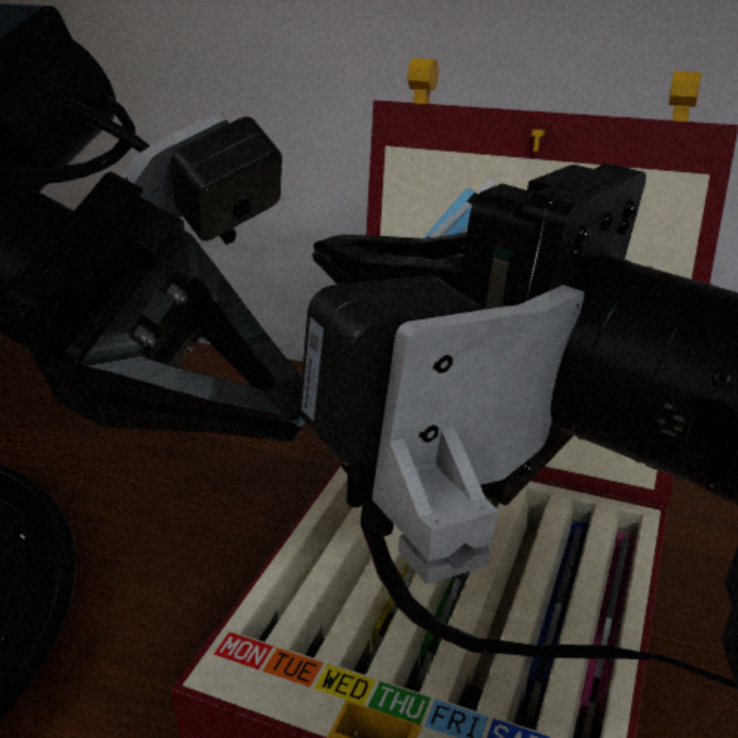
quick check: the surface at <363, 158> or the surface at <394, 410> closer to cam?
[A] the surface at <363, 158>
[B] the surface at <394, 410>
=> B
How far is the surface at <308, 270> from me, looking through this camera?
[A] 1.559 m
[B] 0.412 m
[C] 0.802 m
[D] 0.212 m
=> C
Let me know the depth of the surface at <321, 376>.
[A] 0.213 m
[B] 0.347 m
=> A
What's the camera's distance to the surface at <118, 192>?
[A] 0.191 m
[B] 0.304 m
[C] 0.075 m
[D] 0.120 m
=> B
